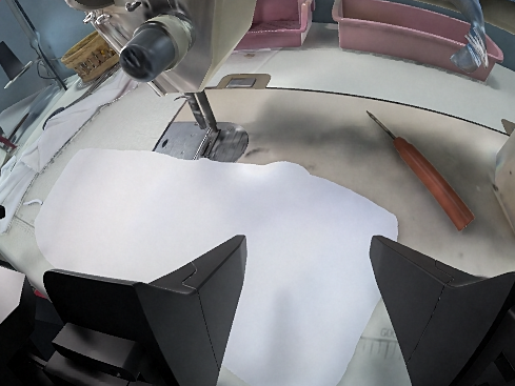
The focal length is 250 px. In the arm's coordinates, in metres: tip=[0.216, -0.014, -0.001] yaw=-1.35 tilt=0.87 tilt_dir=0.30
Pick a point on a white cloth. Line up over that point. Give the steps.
White cloth: at (64, 128)
Where the gripper would land: (308, 274)
Gap right in the image ≈ -0.350 m
Gap up in the image ≈ 0.198 m
Image right, in the arm's axes = (cos(yaw), sin(yaw)) = (cos(-1.35), sin(-1.35)) = (0.219, -0.976)
Image up, in the arm's axes = (-sin(yaw), cos(yaw)) = (0.976, 0.219)
Move = gap right · image right + gap up · image up = -0.350 · (0.219, -0.976) + 0.198 · (0.976, 0.219) = (0.117, 0.385) m
New position = tip + move = (0.216, -0.014) + (0.117, 0.385) = (0.333, 0.371) m
Length of the move = √(0.117² + 0.385²) = 0.402 m
Lined up before moving (within 0.02 m)? 0.402 ≥ 0.02, so no
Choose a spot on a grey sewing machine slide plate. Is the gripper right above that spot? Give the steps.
Grey sewing machine slide plate: at (178, 137)
Where the gripper would land: (308, 274)
Gap right in the image ≈ -0.123 m
Gap up in the image ≈ 0.136 m
Image right, in the arm's axes = (cos(yaw), sin(yaw)) = (cos(-1.35), sin(-1.35)) = (0.219, -0.976)
Image up, in the arm's axes = (-sin(yaw), cos(yaw)) = (0.976, 0.219)
Move = gap right · image right + gap up · image up = -0.123 · (0.219, -0.976) + 0.136 · (0.976, 0.219) = (0.106, 0.150) m
New position = tip + move = (0.216, -0.014) + (0.106, 0.150) = (0.322, 0.136) m
Length of the move = √(0.106² + 0.150²) = 0.184 m
Lined up (within 0.02 m)? 0.184 ≥ 0.02, so no
